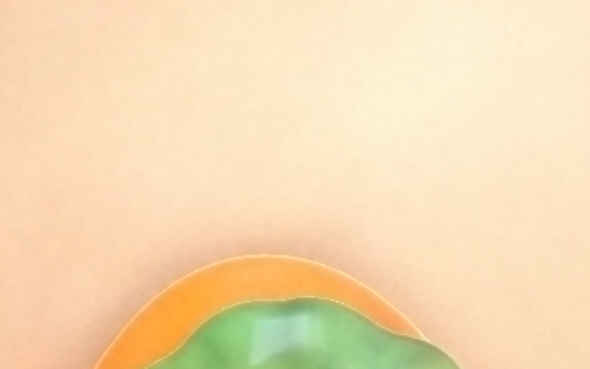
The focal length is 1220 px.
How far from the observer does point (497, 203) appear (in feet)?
0.412

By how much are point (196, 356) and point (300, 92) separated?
1.94 inches

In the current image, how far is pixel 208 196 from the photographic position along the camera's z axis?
0.410ft

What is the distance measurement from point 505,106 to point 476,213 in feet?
0.038

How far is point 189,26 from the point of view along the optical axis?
0.128 metres

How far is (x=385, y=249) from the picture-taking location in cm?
12.4

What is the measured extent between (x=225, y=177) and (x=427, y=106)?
2.2 centimetres

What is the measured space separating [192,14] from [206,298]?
0.125 feet

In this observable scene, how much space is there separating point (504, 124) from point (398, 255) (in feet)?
0.058

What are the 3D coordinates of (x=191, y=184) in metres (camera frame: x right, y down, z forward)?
(-0.011, 0.000, 0.125)

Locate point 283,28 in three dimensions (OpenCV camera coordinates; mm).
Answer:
(-1, -16, 128)

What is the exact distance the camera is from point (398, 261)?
0.124 metres

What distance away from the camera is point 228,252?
0.124m

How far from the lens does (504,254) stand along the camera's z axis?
12.5 centimetres

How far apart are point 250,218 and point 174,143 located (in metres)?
0.011

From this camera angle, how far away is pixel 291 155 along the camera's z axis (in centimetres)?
12.6

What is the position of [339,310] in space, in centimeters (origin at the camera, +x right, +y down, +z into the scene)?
(0.3, 0.9, 8.4)

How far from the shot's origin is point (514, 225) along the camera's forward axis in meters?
0.125
